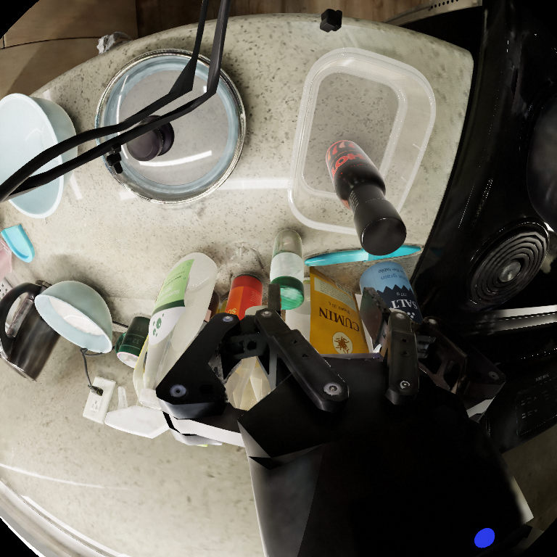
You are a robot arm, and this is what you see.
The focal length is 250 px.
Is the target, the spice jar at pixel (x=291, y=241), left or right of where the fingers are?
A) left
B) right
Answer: A
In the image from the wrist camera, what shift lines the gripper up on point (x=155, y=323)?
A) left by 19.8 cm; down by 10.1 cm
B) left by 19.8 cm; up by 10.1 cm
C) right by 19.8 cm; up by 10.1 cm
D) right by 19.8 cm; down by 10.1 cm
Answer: A
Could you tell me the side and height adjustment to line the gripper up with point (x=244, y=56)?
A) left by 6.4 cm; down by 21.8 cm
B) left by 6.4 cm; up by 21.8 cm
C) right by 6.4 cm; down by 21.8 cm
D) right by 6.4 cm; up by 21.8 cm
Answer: B
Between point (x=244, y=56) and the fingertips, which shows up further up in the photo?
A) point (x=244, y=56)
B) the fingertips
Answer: A
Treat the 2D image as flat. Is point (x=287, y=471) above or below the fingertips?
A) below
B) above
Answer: A
